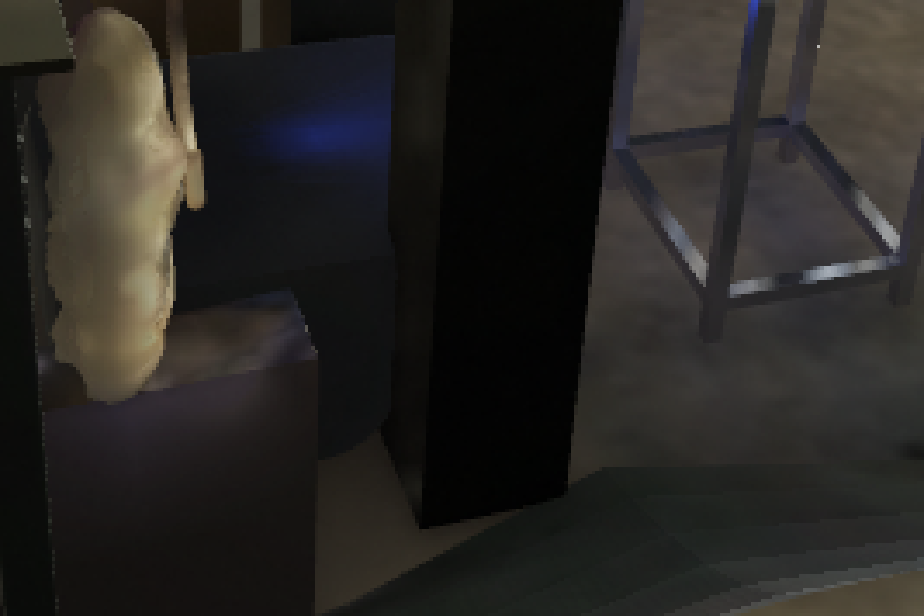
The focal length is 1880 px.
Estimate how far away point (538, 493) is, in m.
1.729
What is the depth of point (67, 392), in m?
1.346
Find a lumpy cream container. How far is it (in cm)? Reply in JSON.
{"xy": [136, 147], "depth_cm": 119.1}
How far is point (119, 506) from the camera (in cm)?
140.4
